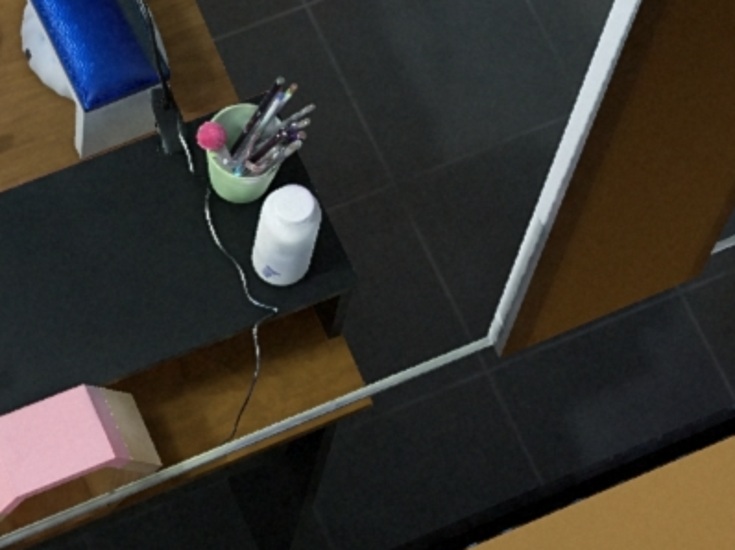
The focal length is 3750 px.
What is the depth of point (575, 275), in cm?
418.5
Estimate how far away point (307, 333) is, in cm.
443.8
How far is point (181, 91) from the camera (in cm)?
456.5
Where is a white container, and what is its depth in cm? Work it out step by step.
Location: (292, 248)
Opposite edges: (257, 232), (313, 244)
Span in the image = √((313 − 257)² + (244 − 232)²) = 57 px
Actual span ≈ 6.5 cm
Depth = focal length × actual span / span in the image = 3750 × 6.5 / 57 = 427.6 cm
